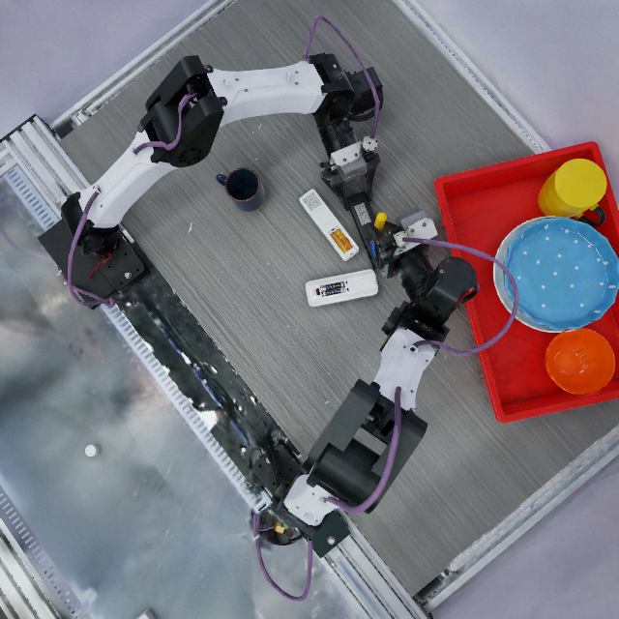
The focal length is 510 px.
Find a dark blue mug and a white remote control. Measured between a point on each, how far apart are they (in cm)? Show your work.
Dark blue mug: pixel (244, 192), depth ~ 100.2 cm
White remote control: pixel (366, 286), depth ~ 95.1 cm
Difference in the image plane ~ 29.7 cm
Depth difference = 100.2 - 95.1 = 5.1 cm
Straight-line distance = sqrt(difference in the image plane**2 + depth difference**2) = sqrt(29.7**2 + 5.1**2) = 30.1 cm
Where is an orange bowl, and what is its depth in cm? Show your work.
Pixel: (576, 373)
Opposite edges: (557, 384), (604, 337)
Span in pixels = sqrt((604 - 557)**2 + (384 - 337)**2) = 66 px
Physical span ~ 11.2 cm
Depth = focal length * physical span / span in pixels = 510 * 11.2 / 66 = 86.5 cm
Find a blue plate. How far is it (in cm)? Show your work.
Pixel: (563, 269)
Opposite edges: (546, 218), (582, 326)
Span in pixels = sqrt((582 - 546)**2 + (326 - 218)**2) = 114 px
Physical span ~ 19.7 cm
Depth = focal length * physical span / span in pixels = 510 * 19.7 / 114 = 88.1 cm
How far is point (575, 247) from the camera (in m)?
0.909
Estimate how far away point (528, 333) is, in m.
0.942
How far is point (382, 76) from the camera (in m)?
1.018
